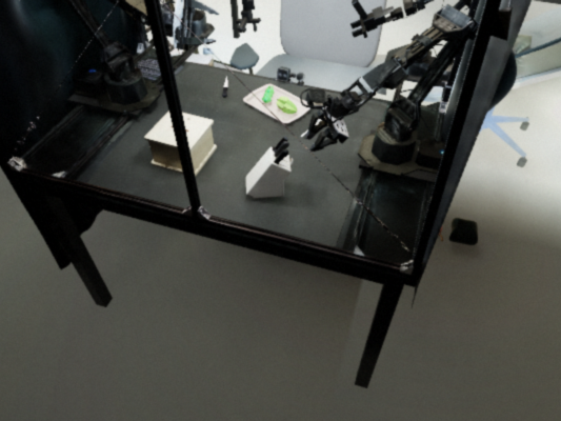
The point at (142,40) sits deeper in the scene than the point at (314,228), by 0.58 m.
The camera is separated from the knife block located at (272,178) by 1.26 m.
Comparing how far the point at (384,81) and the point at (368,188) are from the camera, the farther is the point at (368,188).
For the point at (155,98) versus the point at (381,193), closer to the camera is the point at (381,193).
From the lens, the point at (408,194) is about 1.33 m away.
